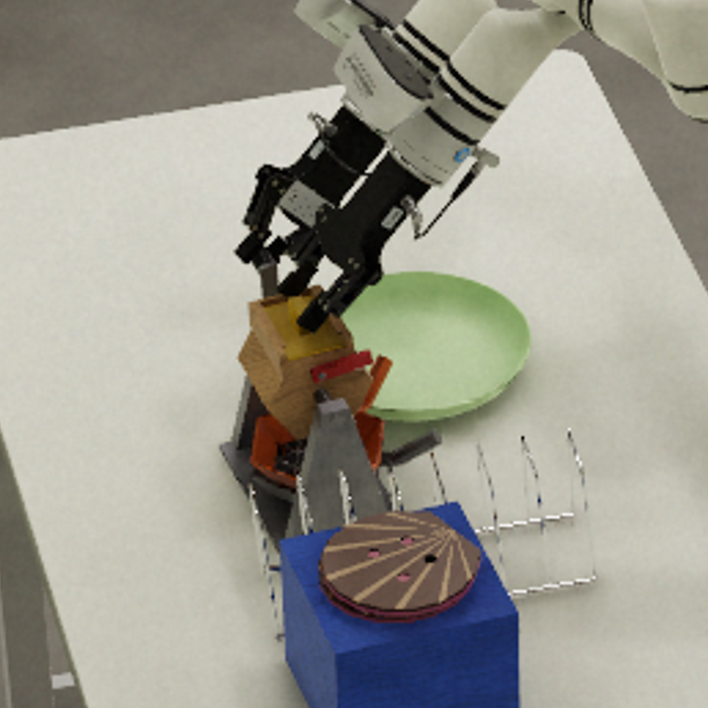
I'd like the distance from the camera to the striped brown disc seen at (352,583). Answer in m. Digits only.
3.57
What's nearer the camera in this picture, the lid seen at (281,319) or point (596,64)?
lid seen at (281,319)
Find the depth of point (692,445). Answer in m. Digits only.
3.91
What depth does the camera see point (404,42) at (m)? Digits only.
3.82
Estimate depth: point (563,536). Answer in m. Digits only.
3.82
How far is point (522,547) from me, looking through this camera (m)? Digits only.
3.81
